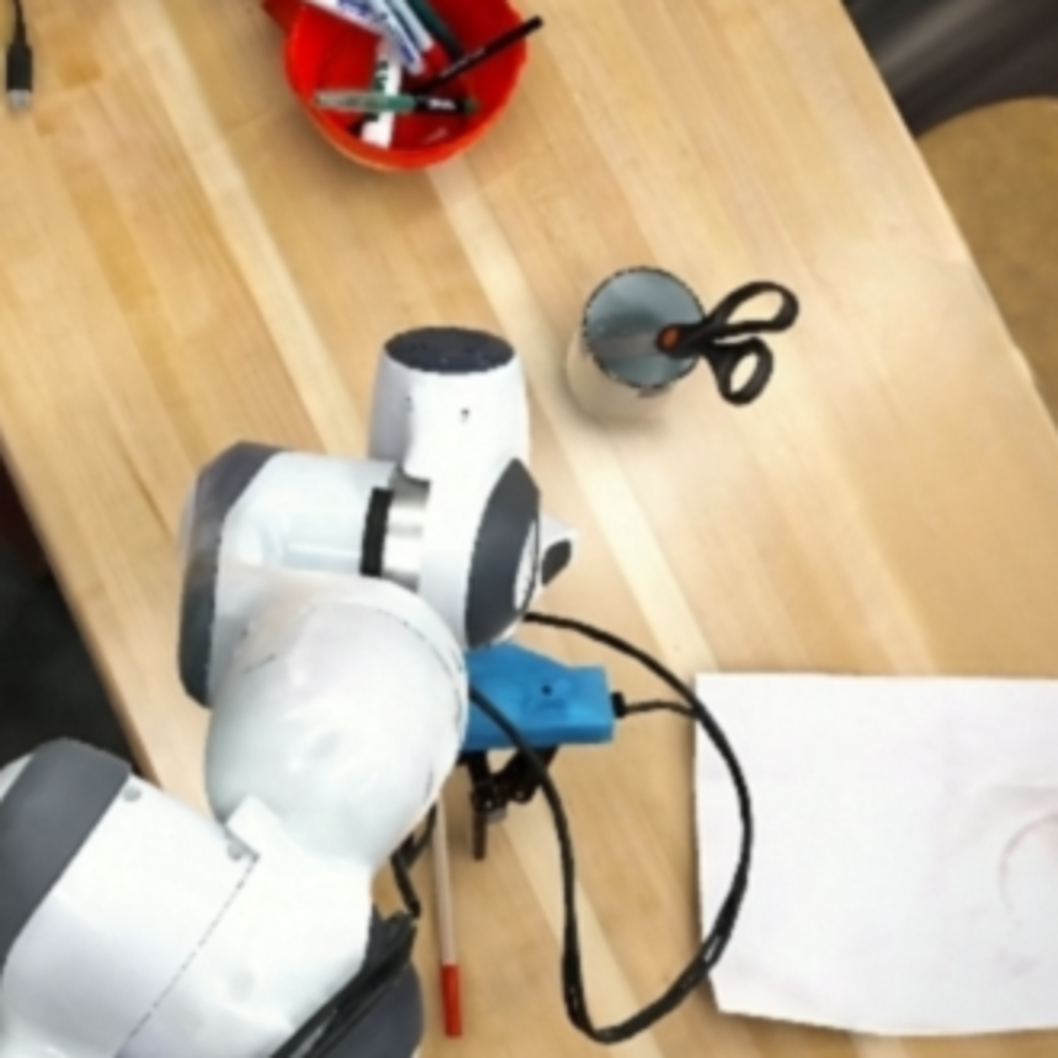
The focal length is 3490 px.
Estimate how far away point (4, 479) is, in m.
2.698
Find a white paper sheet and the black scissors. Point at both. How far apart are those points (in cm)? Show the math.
White paper sheet: at (944, 819), depth ~ 205.4 cm
Black scissors: at (674, 347), depth ~ 202.2 cm
Difference across the image ~ 32.1 cm
Depth difference = 205.4 - 202.2 = 3.2 cm
Distance = sqrt(difference across the image**2 + depth difference**2) = sqrt(32.1**2 + 3.2**2) = 32.3 cm
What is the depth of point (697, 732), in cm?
205.6
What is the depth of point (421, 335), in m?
1.848
